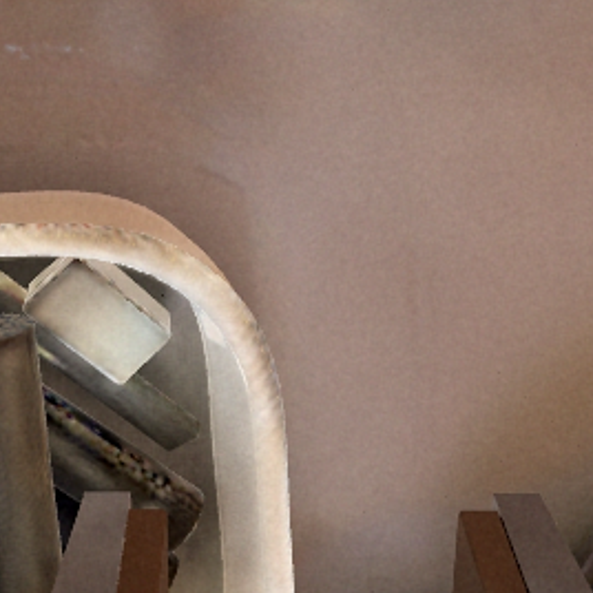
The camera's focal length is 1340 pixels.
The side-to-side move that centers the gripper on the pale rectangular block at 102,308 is 22 mm to the left.
